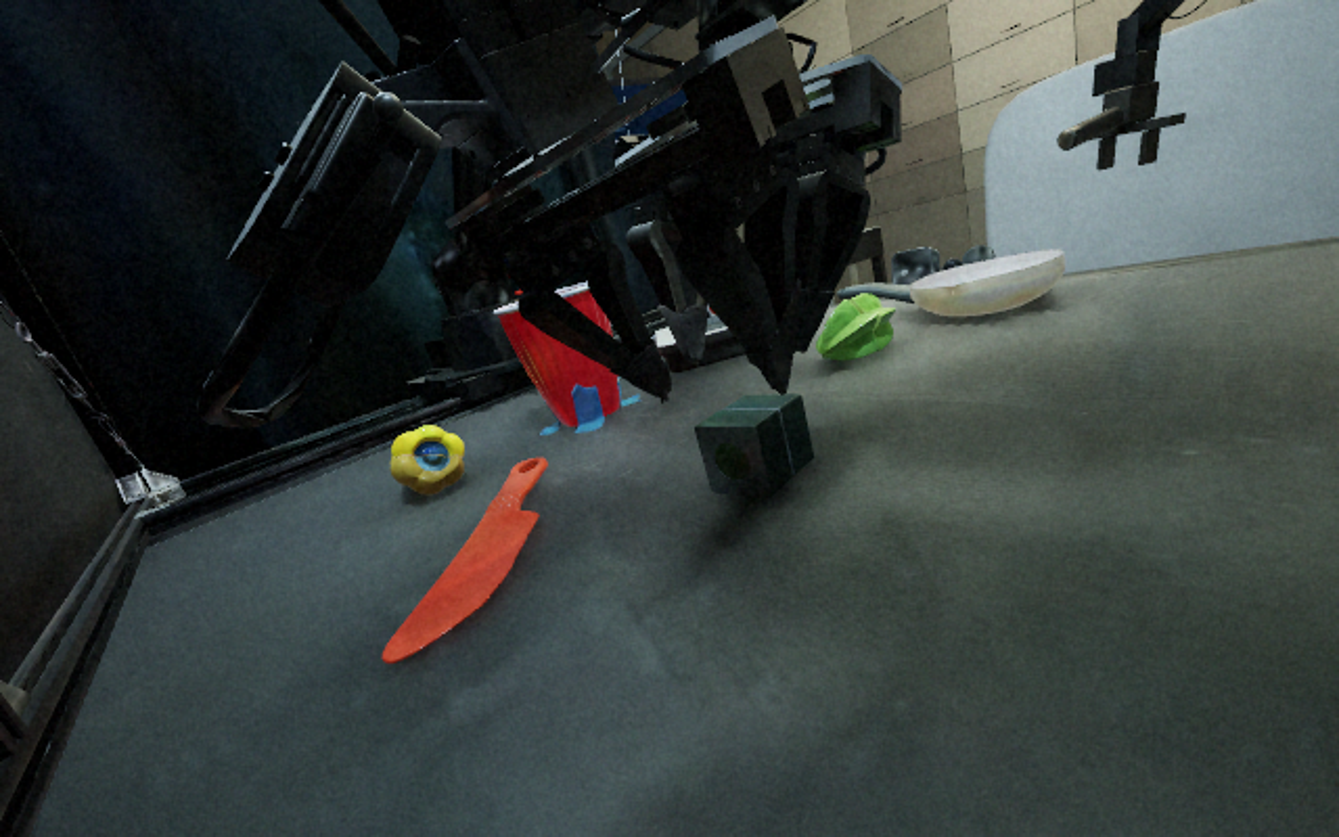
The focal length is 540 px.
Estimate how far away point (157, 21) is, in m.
0.641
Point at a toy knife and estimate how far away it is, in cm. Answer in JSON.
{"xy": [465, 595], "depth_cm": 23.8}
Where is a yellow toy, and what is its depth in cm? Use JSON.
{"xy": [442, 440], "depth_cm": 39.9}
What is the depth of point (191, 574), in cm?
37.7
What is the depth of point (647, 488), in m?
0.302
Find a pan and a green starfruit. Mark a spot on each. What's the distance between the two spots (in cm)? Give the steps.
Pan: pixel (948, 289), depth ≈ 44.4 cm
Green starfruit: pixel (835, 337), depth ≈ 42.4 cm
Offset across the image ≈ 10.9 cm
Depth offset = 44.4 - 42.4 = 2.0 cm
Straight-line distance = sqrt(offset across the image^2 + depth offset^2) = sqrt(10.9^2 + 2.0^2) = 11.1 cm
